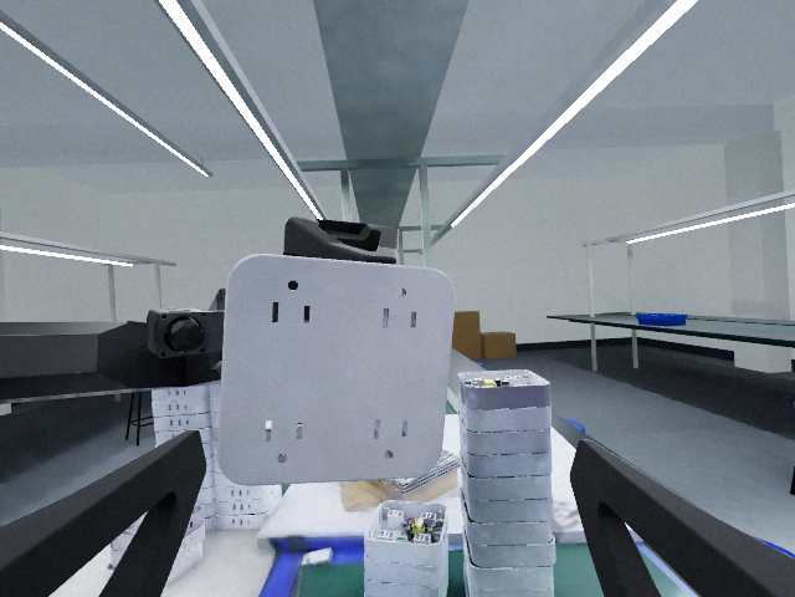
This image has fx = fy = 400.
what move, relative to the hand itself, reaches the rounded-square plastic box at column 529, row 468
Right by 5.7 inches; down by 10.5 inches; forward by 9.6 inches.
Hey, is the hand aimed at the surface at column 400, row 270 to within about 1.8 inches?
Yes.
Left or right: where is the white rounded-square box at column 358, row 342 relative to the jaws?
Left.
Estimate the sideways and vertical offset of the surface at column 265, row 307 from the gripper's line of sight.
Left by 1.9 inches; up by 0.6 inches.
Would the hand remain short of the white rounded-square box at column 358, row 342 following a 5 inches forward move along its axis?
No.
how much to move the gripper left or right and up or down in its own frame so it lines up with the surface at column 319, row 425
Left by 1.2 inches; down by 1.3 inches.
